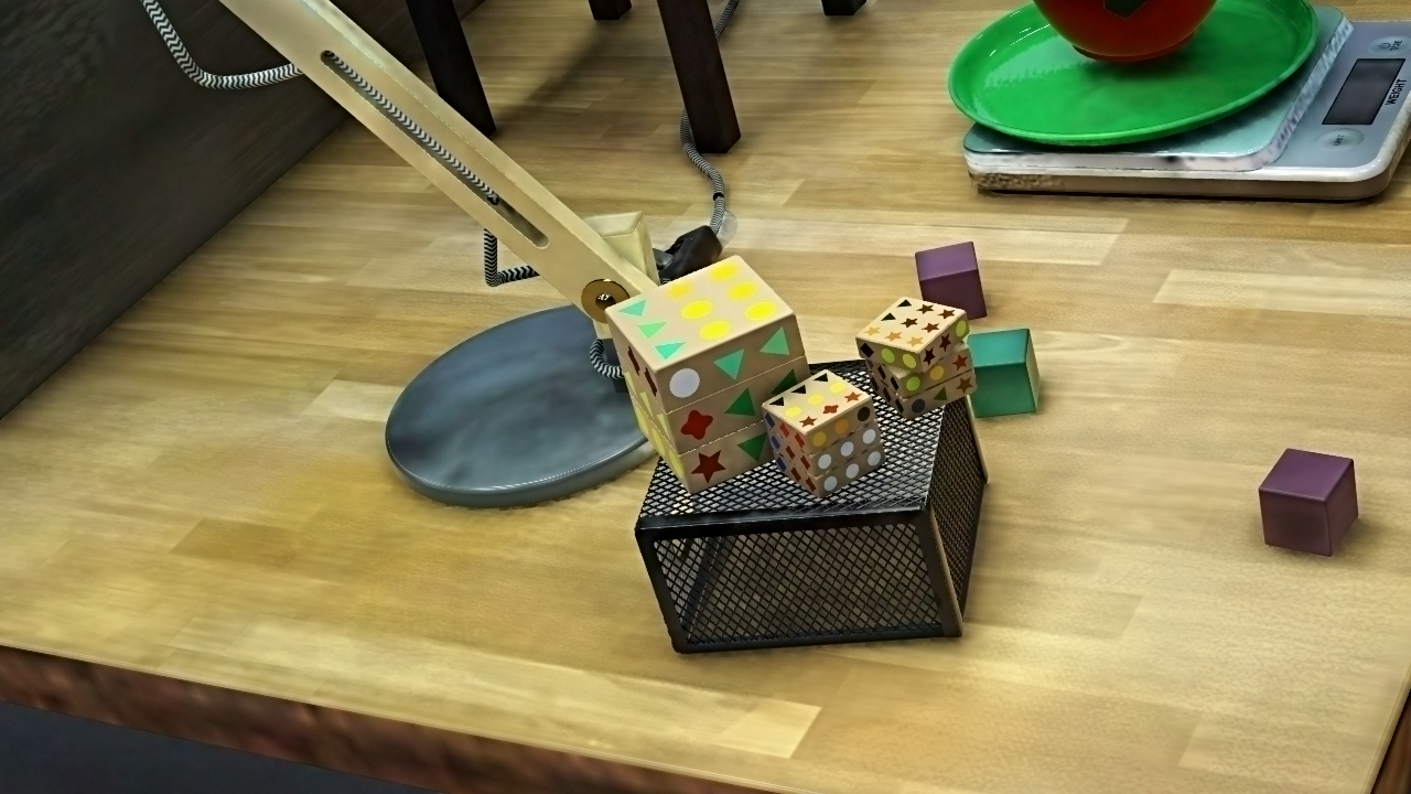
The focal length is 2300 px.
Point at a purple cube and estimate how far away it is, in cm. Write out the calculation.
Position in the image: (1325, 500)
Edges: (1300, 551), (1316, 453)
Apparent size = √((1316 − 1300)² + (551 − 453)²) = 99 px
Actual size ≈ 3.6 cm
Distance from the camera = focal length × actual size ÷ apparent size = 2300 × 3.6 ÷ 99 = 83.6 cm
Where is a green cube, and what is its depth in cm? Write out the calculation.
Position in the image: (995, 381)
Edges: (998, 330), (1007, 415)
Apparent size = √((1007 − 998)² + (415 − 330)²) = 85 px
Actual size ≈ 3.6 cm
Distance from the camera = focal length × actual size ÷ apparent size = 2300 × 3.6 ÷ 85 = 97.4 cm
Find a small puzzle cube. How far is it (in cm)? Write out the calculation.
Position in the image: (810, 417)
Edges: (797, 383), (851, 482)
Apparent size = √((851 − 797)² + (482 − 383)²) = 113 px
Actual size ≈ 4.1 cm
Distance from the camera = focal length × actual size ÷ apparent size = 2300 × 4.1 ÷ 113 = 83.5 cm
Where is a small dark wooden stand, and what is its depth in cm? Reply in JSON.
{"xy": [702, 92], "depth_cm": 118.4}
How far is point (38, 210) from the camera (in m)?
1.160
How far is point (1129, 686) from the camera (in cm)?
78.5
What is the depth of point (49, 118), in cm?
116.2
